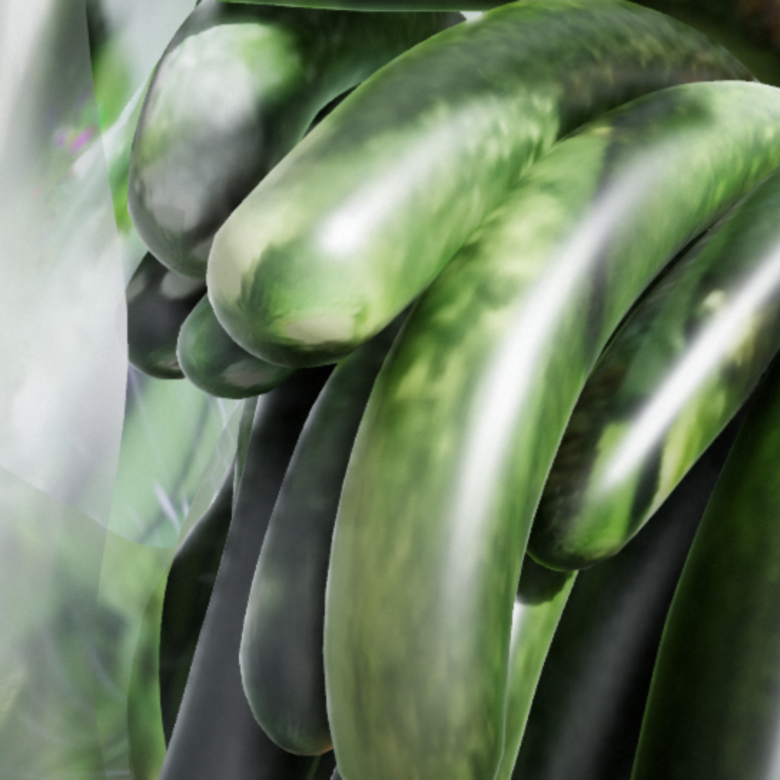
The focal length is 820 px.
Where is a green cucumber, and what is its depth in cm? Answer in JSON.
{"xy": [355, 235], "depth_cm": 12.8}
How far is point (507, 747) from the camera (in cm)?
14.9
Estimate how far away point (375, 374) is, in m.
0.167
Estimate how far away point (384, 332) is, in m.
0.175
